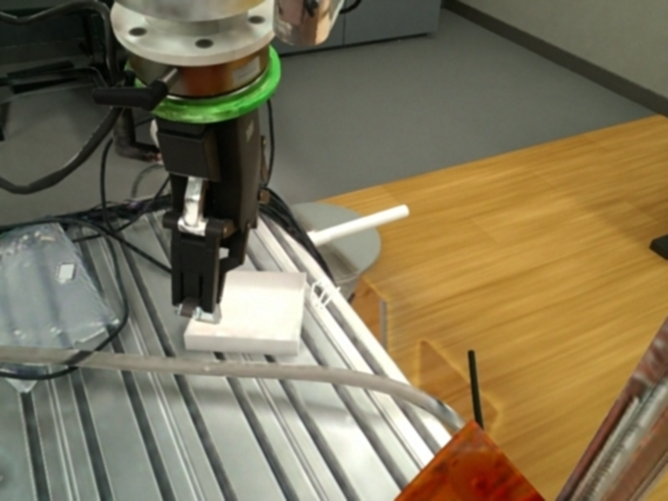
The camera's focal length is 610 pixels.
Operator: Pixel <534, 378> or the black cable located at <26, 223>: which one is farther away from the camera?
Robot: Pixel <534, 378> is the farther one.
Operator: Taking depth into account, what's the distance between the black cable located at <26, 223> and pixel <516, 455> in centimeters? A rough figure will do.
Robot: About 112 centimetres apart.
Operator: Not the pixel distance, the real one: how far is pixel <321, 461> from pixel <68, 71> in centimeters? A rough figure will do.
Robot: Estimated: 195 centimetres.
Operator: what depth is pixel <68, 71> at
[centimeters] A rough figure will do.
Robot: Around 205 centimetres.
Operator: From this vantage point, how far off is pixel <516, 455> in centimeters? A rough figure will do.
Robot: 135 centimetres.
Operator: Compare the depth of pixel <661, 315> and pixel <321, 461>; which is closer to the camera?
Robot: The nearer one is pixel <321, 461>.
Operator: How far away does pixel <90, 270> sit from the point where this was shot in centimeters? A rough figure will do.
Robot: Depth: 66 centimetres.
